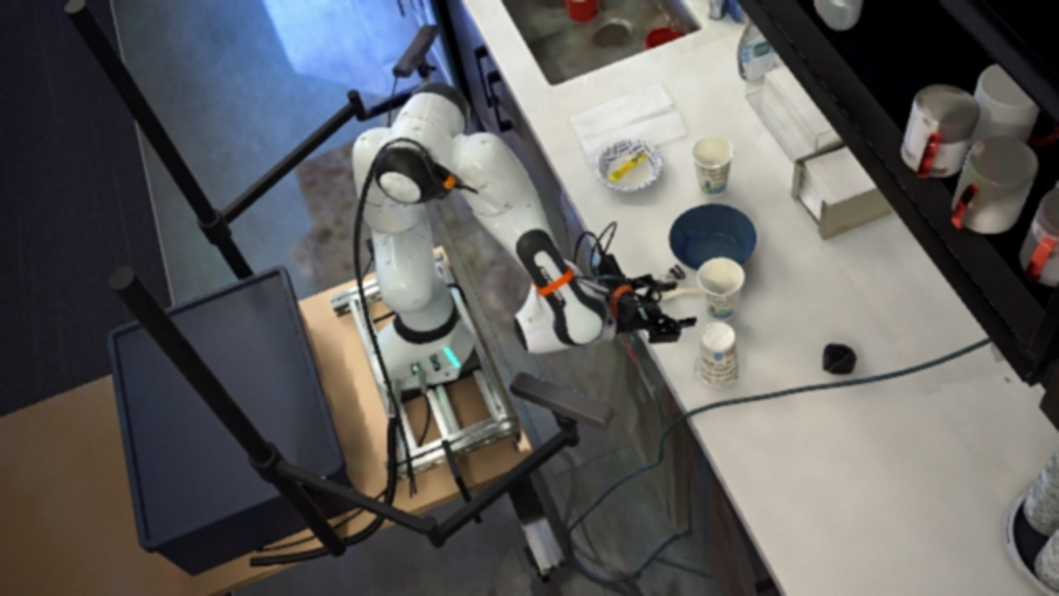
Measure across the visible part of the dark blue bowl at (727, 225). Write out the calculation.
Actual size ≈ 17.5 cm
Edges: (670, 246), (754, 227)
Size in pixels = √((754 - 670)² + (246 - 227)²) = 86 px
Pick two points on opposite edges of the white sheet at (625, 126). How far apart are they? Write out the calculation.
Actual size ≈ 23.0 cm
Edges: (582, 143), (673, 108)
Size in pixels = √((673 - 582)² + (143 - 108)²) = 97 px
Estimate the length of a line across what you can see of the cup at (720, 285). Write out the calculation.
Actual size ≈ 12.6 cm
Edges: (720, 258), (720, 320)
Size in pixels = 320 - 258 = 62 px
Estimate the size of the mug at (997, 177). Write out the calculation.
Actual size ≈ 12.4 cm
Edges: (980, 233), (1010, 137)
Size in pixels = √((1010 - 980)² + (233 - 137)²) = 101 px
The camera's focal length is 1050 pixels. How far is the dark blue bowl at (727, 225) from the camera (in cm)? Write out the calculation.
Distance = focal length × actual size / size in pixels = 1050 × 17.5 / 86 = 213.7 cm
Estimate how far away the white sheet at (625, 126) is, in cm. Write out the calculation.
Distance = focal length × actual size / size in pixels = 1050 × 23.0 / 97 = 249.0 cm
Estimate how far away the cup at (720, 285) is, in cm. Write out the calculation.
Distance = focal length × actual size / size in pixels = 1050 × 12.6 / 62 = 213.4 cm
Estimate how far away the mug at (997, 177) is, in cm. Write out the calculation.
Distance = focal length × actual size / size in pixels = 1050 × 12.4 / 101 = 128.9 cm
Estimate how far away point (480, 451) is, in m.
2.139
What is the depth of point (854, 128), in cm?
146.8
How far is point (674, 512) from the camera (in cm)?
255.3
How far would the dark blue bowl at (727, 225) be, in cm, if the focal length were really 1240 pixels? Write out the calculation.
Distance = focal length × actual size / size in pixels = 1240 × 17.5 / 86 = 252.3 cm
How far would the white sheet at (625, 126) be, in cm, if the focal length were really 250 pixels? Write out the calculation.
Distance = focal length × actual size / size in pixels = 250 × 23.0 / 97 = 59.3 cm
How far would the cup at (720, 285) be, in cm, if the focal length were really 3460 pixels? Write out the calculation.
Distance = focal length × actual size / size in pixels = 3460 × 12.6 / 62 = 703.2 cm
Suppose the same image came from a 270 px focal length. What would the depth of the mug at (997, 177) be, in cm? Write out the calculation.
Distance = focal length × actual size / size in pixels = 270 × 12.4 / 101 = 33.1 cm
